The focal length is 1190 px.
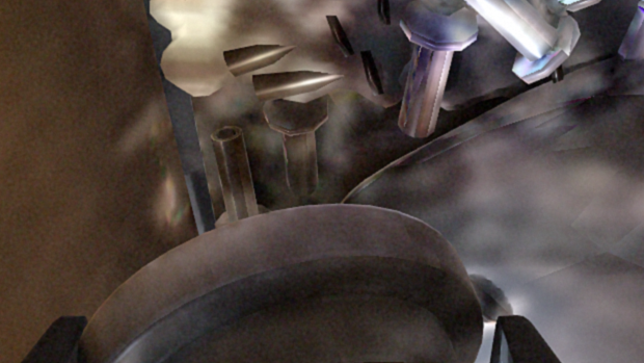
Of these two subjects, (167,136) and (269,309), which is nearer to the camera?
(269,309)

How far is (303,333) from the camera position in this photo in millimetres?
111

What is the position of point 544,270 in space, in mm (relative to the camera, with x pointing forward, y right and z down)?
(199, 37, 15)

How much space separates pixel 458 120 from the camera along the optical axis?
218mm

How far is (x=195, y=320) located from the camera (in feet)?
0.37

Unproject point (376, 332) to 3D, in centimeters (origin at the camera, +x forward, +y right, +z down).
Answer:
(11.3, 0.5, 1.4)

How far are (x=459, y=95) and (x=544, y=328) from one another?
0.140ft

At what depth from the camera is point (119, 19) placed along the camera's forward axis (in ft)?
0.69

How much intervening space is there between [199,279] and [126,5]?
4.32 inches

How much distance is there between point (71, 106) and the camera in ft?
0.64

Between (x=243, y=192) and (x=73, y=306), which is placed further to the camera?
(x=243, y=192)

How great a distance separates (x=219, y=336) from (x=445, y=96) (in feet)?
0.32

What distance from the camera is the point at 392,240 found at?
116 millimetres

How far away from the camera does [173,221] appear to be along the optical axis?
24.1 centimetres

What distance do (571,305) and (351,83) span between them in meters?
0.05

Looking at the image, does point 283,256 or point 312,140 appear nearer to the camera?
point 283,256

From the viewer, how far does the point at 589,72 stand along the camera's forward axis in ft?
0.62
